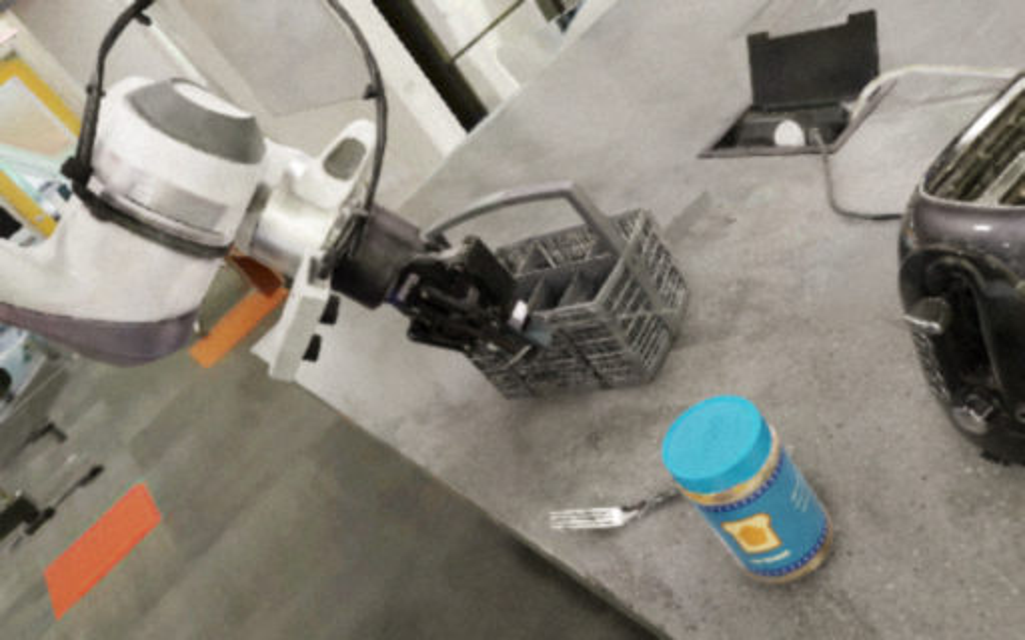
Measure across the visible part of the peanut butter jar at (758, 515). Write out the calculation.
Real size: about 7.1 cm
Edges: (721, 540), (807, 484)
Apparent size = sqrt((807 - 721)^2 + (540 - 484)^2) = 103 px
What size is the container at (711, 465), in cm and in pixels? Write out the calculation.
Real size: about 7.0 cm
Edges: (672, 475), (761, 416)
Apparent size = sqrt((761 - 672)^2 + (475 - 416)^2) = 107 px
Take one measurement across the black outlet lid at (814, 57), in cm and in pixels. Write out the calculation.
Real size: about 8.7 cm
Edges: (811, 30), (819, 99)
Apparent size = sqrt((819 - 811)^2 + (99 - 30)^2) = 69 px
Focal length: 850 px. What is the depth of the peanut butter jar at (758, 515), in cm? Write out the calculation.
Distance from the camera = focal length * real size / apparent size = 850 * 7.1 / 103 = 58.6 cm
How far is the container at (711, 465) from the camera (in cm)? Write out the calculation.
Distance from the camera = focal length * real size / apparent size = 850 * 7.0 / 107 = 55.6 cm
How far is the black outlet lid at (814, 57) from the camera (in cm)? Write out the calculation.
Distance from the camera = focal length * real size / apparent size = 850 * 8.7 / 69 = 107.2 cm
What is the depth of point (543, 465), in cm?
86.2
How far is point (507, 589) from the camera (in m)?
2.20
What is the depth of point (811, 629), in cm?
56.5
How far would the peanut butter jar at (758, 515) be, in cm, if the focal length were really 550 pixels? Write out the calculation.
Distance from the camera = focal length * real size / apparent size = 550 * 7.1 / 103 = 37.9 cm
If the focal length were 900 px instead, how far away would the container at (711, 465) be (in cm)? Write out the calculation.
Distance from the camera = focal length * real size / apparent size = 900 * 7.0 / 107 = 58.9 cm
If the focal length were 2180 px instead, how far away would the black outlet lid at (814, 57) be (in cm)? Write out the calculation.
Distance from the camera = focal length * real size / apparent size = 2180 * 8.7 / 69 = 274.9 cm
